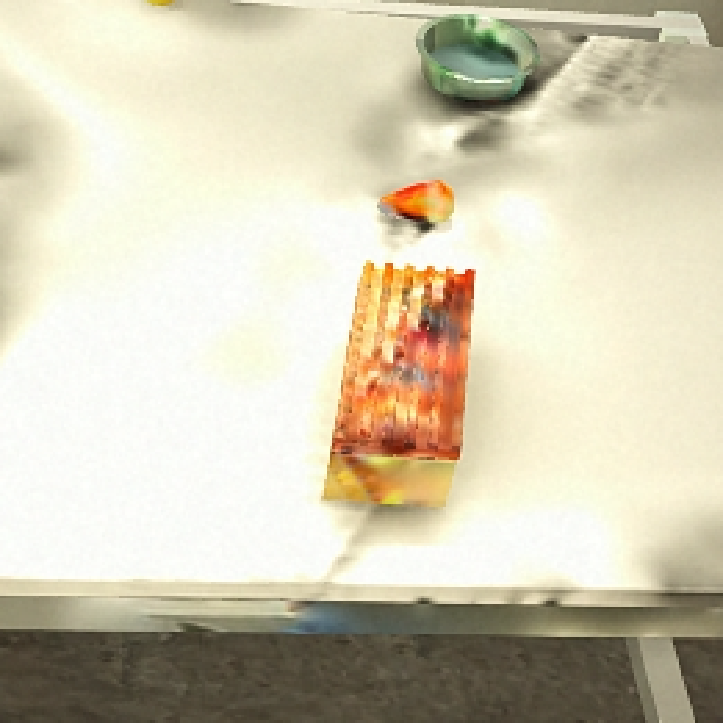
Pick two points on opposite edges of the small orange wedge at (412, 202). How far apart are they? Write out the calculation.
Real size ≈ 7.2 cm
Edges: (379, 202), (454, 202)
Apparent size = 454 − 379 = 75 px
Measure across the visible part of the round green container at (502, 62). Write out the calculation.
Real size ≈ 13.2 cm
Edges: (421, 58), (539, 58)
Apparent size = 539 − 421 = 118 px
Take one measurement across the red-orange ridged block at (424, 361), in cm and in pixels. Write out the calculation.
Real size ≈ 9.8 cm
Edges: (349, 356), (468, 365)
Apparent size = √((468 − 349)² + (365 − 356)²) = 119 px
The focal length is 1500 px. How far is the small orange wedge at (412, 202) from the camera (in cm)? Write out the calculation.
Depth = focal length × real size / apparent size = 1500 × 7.2 / 75 = 144.0 cm
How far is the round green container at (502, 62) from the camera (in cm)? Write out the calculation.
Depth = focal length × real size / apparent size = 1500 × 13.2 / 118 = 167.8 cm
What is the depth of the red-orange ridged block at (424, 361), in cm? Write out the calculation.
Depth = focal length × real size / apparent size = 1500 × 9.8 / 119 = 123.5 cm
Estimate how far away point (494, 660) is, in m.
2.09
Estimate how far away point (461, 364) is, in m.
1.23
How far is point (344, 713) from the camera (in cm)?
200.5
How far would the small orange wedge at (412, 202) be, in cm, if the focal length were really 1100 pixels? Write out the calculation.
Depth = focal length × real size / apparent size = 1100 × 7.2 / 75 = 105.6 cm
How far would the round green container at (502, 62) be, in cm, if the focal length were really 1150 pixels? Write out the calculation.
Depth = focal length × real size / apparent size = 1150 × 13.2 / 118 = 128.6 cm
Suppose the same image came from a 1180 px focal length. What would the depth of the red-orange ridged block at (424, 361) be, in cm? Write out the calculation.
Depth = focal length × real size / apparent size = 1180 × 9.8 / 119 = 97.2 cm
